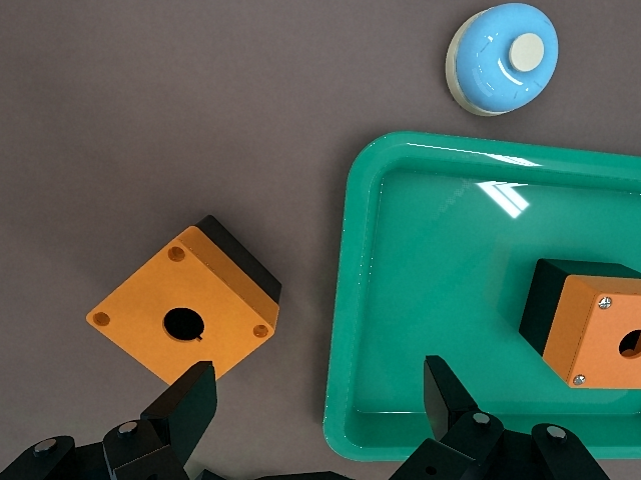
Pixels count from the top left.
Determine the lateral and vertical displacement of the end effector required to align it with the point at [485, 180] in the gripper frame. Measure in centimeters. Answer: To center the point at [485, 180] on the tool axis, the gripper moves 11.2 cm right and 8.6 cm up.
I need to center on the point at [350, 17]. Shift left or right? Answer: For alignment with the point at [350, 17], the direction of travel is right.
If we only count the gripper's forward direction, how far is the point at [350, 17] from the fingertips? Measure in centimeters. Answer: Along where the gripper points, the separation between its tips and the point at [350, 17] is 8.9 cm.
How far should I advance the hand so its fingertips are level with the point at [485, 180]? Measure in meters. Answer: The approach depth from the fingertips to the point at [485, 180] is about 0.111 m.
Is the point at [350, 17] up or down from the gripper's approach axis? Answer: To aim directly at the point at [350, 17], the end effector must shift, in its own frame, up.
